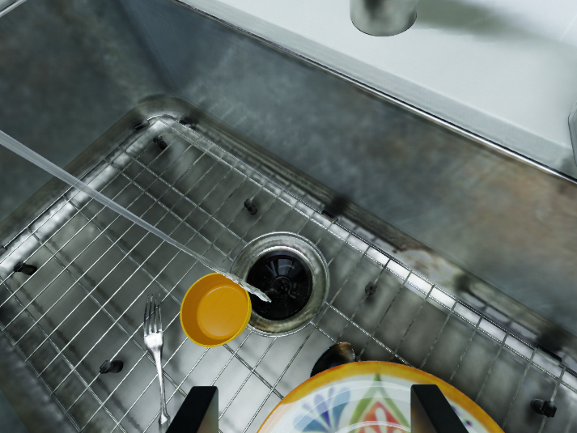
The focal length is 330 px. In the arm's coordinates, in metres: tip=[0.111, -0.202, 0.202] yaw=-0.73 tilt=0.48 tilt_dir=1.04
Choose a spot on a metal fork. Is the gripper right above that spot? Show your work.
Metal fork: pixel (154, 347)
Where the gripper would land: (336, 378)
Error right in the picture ≈ -0.194 m
Error up in the picture ≈ 0.028 m
Picture right, in the arm's axes = (cos(yaw), sin(yaw)) = (cos(-0.73), sin(-0.73)) = (0.745, -0.667)
Picture up, in the arm's axes = (-sin(yaw), cos(yaw)) = (0.667, 0.745)
Move = error right × picture right + error up × picture up = -0.194 × (0.745, -0.667) + 0.028 × (0.667, 0.745) = (-0.126, 0.150) m
New position = tip + move = (0.111, -0.202) + (-0.126, 0.150) = (-0.015, -0.052) m
Length of the move = √((-0.126)² + 0.150²) = 0.196 m
Lined up (within 0.02 m)? 0.196 ≥ 0.02, so no
